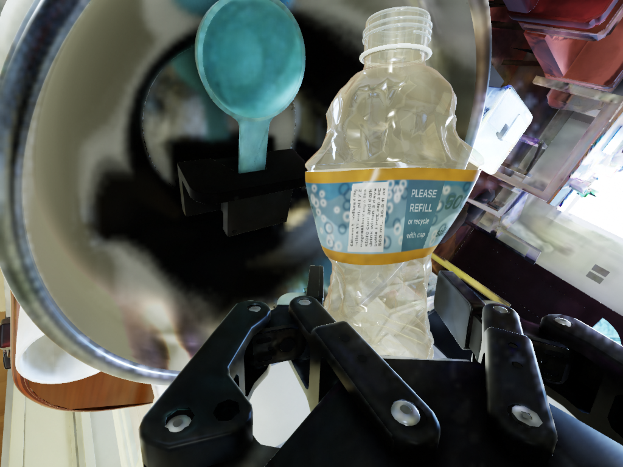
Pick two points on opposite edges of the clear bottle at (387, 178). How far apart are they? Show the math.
Physical span ~ 7.0 cm
Opposite edges: (310, 158), (467, 199)
Span in pixels = sqrt((467 - 310)**2 + (199 - 158)**2) = 162 px
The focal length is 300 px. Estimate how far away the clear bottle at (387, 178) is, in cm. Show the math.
Distance from the camera = focal length * physical span / span in pixels = 300 * 7.0 / 162 = 13.0 cm
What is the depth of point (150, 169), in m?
0.229
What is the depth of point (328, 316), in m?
0.106
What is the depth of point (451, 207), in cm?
13.1
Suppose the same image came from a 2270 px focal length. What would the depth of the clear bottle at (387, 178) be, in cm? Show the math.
Distance from the camera = focal length * physical span / span in pixels = 2270 * 7.0 / 162 = 98.1 cm
